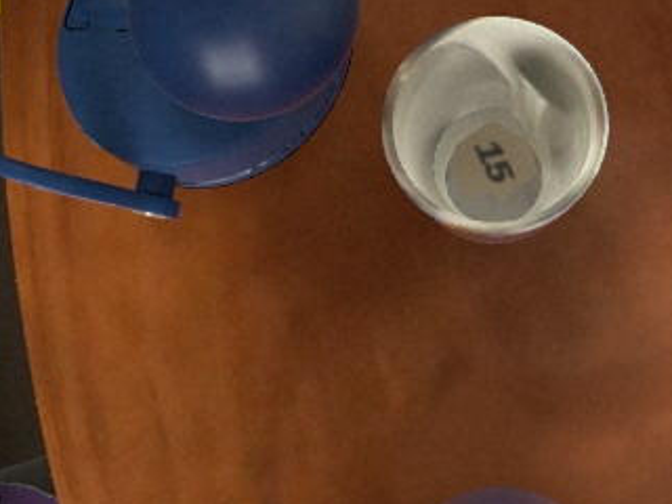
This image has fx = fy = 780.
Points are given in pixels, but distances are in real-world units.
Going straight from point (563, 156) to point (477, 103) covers 4 cm.
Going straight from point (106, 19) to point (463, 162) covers 15 cm.
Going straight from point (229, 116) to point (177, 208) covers 6 cm.
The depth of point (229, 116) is 27 cm.
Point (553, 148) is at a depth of 29 cm.
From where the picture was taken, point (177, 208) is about 31 cm away.
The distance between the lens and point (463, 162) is 29 cm.
